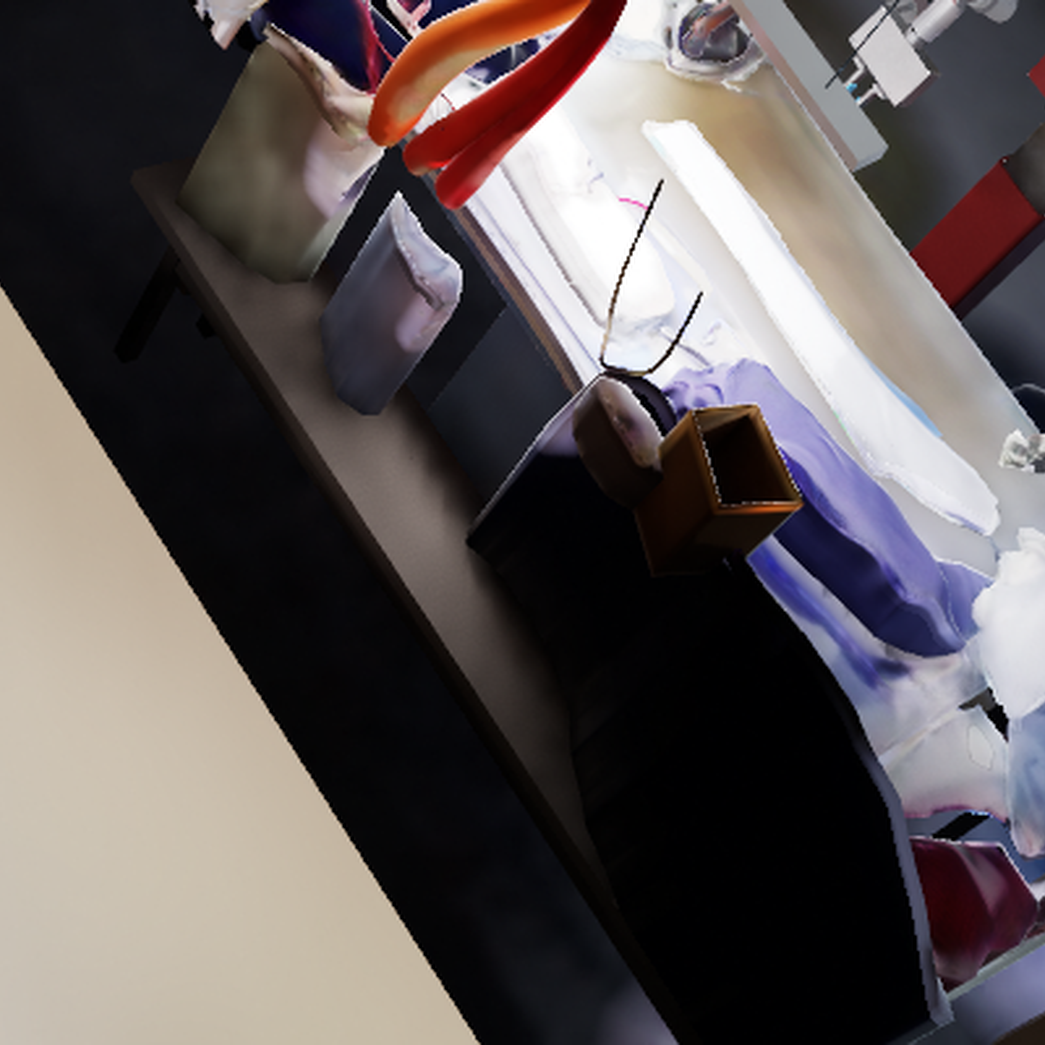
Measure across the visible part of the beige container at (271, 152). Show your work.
Real size ≈ 24.3 cm
Edge pixels: (217, 122), (357, 200)
Size in pixels = √((357 − 217)² + (200 − 122)²) = 160 px
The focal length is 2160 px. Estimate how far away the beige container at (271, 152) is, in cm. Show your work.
Depth = focal length × real size / size in pixels = 2160 × 24.3 / 160 = 328.1 cm
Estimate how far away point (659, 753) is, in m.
3.122
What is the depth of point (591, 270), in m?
3.255
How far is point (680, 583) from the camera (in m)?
3.129
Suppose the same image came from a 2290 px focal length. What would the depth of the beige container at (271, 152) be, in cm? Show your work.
Depth = focal length × real size / size in pixels = 2290 × 24.3 / 160 = 347.8 cm
